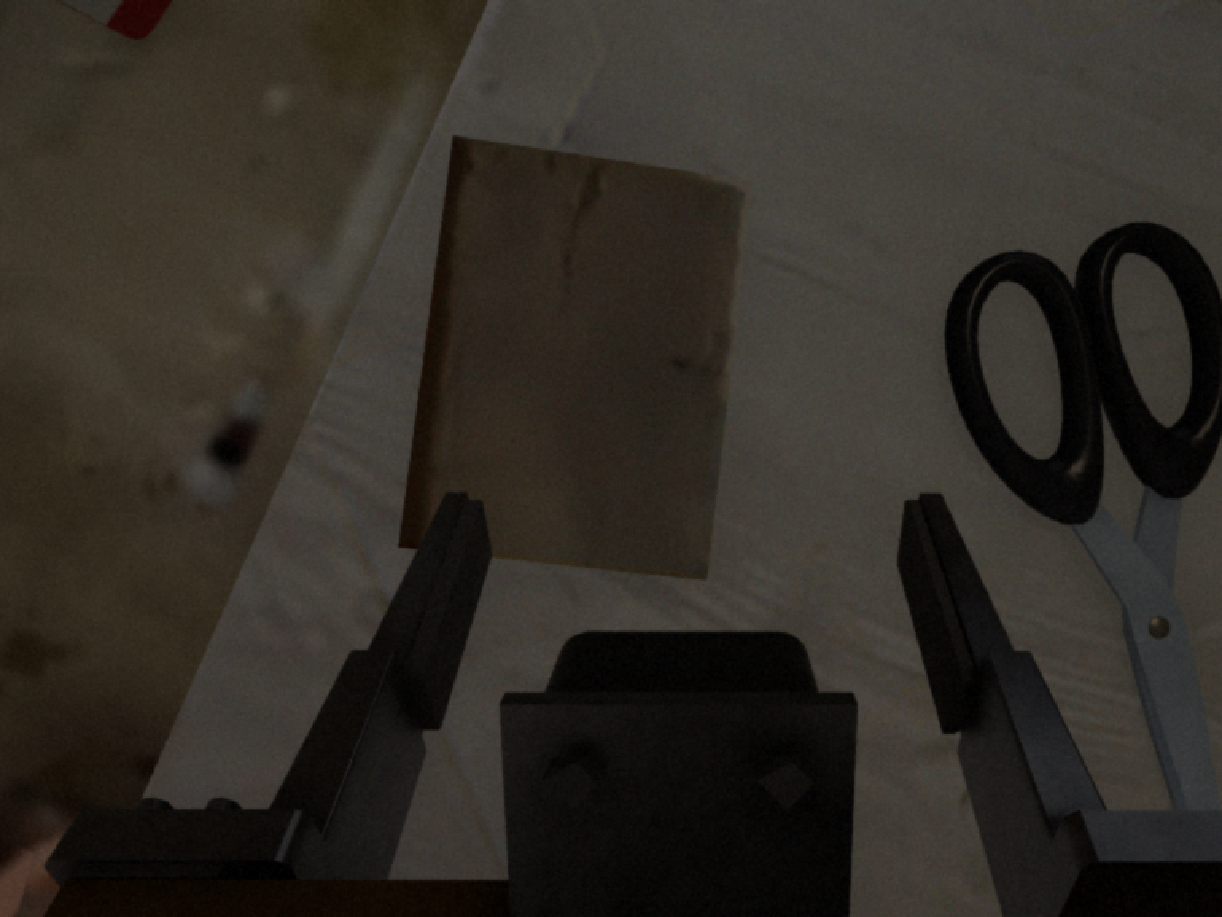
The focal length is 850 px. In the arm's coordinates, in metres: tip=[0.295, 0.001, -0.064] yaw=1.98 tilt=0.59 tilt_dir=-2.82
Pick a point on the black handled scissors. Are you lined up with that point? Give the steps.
Black handled scissors: at (1157, 659)
Going straight down, the gripper lands at: (687, 512)
Gap right in the picture ≈ 0.124 m
Gap up in the picture ≈ -0.041 m
Picture right, in the arm's axes = (cos(yaw), sin(yaw)) = (cos(1.98), sin(1.98)) = (-0.398, 0.917)
Picture up, in the arm's axes = (-sin(yaw), cos(yaw)) = (-0.917, -0.398)
Move = gap right × picture right + gap up × picture up = 0.124 × (-0.398, 0.917) + (-0.041) × (-0.917, -0.398) = (-0.012, 0.130) m
Target = tip + move = (0.295, 0.001) + (-0.012, 0.130) = (0.283, 0.131) m
Distance to move = √((-0.012)² + 0.130²) = 0.131 m
Lined up (within 0.02 m)? 0.131 ≥ 0.02, so no
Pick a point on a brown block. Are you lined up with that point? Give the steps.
Brown block: at (559, 365)
Going straight down, the gripper lands at: (687, 512)
Gap right in the picture ≈ -0.029 m
Gap up in the picture ≈ 0.033 m
Picture right, in the arm's axes = (cos(yaw), sin(yaw)) = (cos(1.98), sin(1.98)) = (-0.398, 0.917)
Picture up, in the arm's axes = (-sin(yaw), cos(yaw)) = (-0.917, -0.398)
Move = gap right × picture right + gap up × picture up = -0.029 × (-0.398, 0.917) + 0.033 × (-0.917, -0.398) = (-0.019, -0.040) m
Target = tip + move = (0.295, 0.001) + (-0.019, -0.040) = (0.276, -0.039) m
Distance to move = √((-0.019)² + (-0.040)²) = 0.044 m
Lined up (within 0.02 m)? 0.044 ≥ 0.02, so no
